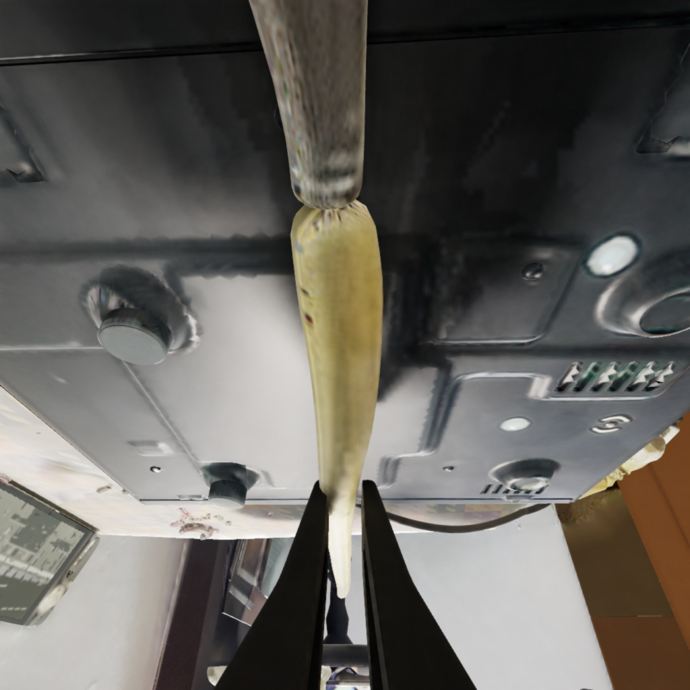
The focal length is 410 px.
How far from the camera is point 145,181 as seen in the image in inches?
2.87

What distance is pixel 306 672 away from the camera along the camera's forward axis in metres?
0.070

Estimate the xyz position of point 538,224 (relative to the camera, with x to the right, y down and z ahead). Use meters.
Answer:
(0.037, -0.023, 0.078)

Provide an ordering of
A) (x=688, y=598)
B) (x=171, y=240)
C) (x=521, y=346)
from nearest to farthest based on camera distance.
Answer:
(x=171, y=240) → (x=521, y=346) → (x=688, y=598)

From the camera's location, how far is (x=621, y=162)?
6.8 cm

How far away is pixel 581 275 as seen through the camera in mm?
87

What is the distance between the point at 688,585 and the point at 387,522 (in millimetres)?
1038

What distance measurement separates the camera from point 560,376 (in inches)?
4.41

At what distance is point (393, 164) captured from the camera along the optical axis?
69 millimetres

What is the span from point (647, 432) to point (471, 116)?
0.425 feet

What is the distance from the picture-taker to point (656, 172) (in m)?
0.070

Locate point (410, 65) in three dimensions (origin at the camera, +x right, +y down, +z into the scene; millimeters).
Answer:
(9, -40, 58)

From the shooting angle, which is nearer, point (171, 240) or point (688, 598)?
point (171, 240)

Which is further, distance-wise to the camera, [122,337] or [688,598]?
[688,598]

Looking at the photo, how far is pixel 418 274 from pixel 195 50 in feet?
0.175

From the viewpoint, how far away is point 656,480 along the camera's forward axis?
3.014ft

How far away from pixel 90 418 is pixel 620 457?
191 millimetres
